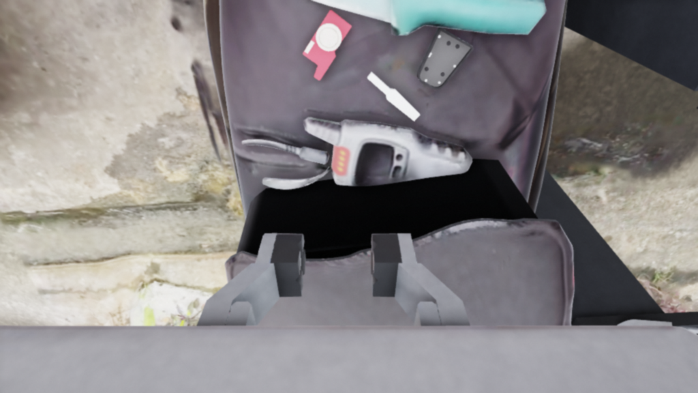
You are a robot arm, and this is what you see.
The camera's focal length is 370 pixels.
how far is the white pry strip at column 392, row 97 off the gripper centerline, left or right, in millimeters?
38 millimeters to the right
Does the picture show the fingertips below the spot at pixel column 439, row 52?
yes
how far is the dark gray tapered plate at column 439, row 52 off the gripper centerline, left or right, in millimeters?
69 millimeters to the right
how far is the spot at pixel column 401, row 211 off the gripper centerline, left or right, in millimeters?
44 millimeters to the right
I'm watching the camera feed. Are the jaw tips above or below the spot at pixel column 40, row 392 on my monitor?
above
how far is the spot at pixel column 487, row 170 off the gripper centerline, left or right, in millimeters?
119 millimeters to the right
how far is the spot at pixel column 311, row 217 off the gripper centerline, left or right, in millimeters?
25 millimeters to the left
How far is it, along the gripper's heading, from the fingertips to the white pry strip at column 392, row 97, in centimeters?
16.7 centimeters
